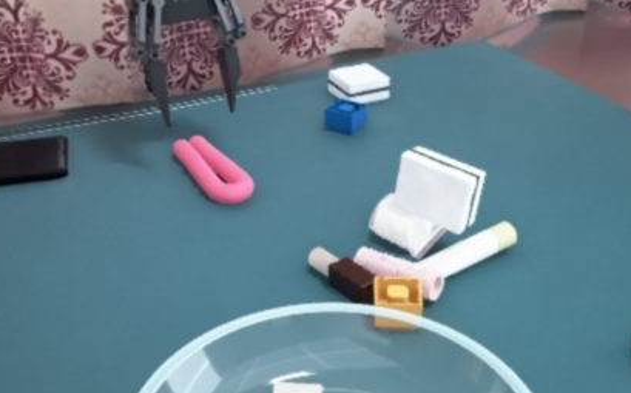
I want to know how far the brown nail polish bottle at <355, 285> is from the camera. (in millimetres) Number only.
616

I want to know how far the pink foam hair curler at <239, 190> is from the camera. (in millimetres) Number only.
744

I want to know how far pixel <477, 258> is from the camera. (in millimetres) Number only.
659

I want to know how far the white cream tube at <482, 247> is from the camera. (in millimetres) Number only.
661

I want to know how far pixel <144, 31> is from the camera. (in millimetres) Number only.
728

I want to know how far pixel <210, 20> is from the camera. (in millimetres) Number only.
784

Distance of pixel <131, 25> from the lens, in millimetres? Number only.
752

